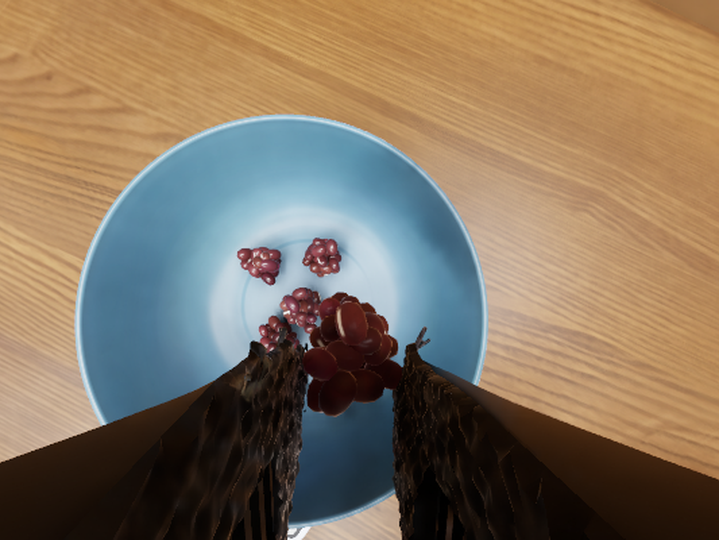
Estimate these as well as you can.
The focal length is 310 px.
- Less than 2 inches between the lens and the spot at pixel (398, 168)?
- nope
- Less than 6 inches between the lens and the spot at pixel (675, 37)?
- nope
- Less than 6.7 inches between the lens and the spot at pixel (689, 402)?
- nope
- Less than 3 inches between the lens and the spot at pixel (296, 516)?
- nope
